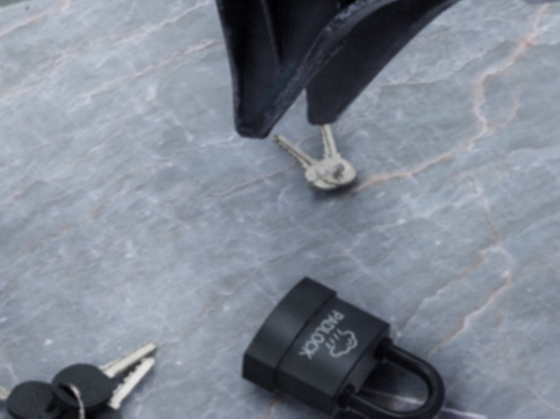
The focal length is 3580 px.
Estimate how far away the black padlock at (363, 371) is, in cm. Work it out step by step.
Physical size ≈ 9.0 cm
Endpoints: (264, 322), (441, 410)
Apparent size = √((441 − 264)² + (410 − 322)²) = 198 px
Depth = focal length × physical size ÷ apparent size = 3580 × 9.0 ÷ 198 = 162.7 cm
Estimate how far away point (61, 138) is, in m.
1.78
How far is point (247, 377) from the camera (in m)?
1.65
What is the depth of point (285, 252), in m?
1.72
